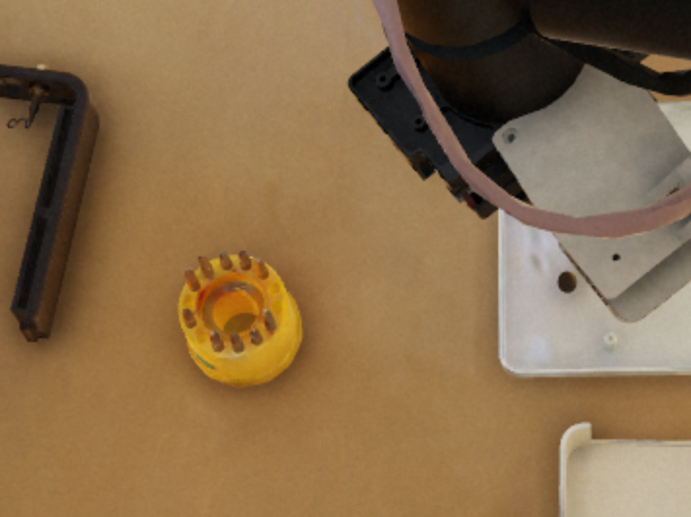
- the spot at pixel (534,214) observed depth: 69 cm
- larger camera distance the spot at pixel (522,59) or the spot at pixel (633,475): the spot at pixel (633,475)
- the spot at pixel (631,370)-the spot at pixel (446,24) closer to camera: the spot at pixel (446,24)
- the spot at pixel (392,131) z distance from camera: 83 cm
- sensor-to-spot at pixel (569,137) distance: 80 cm
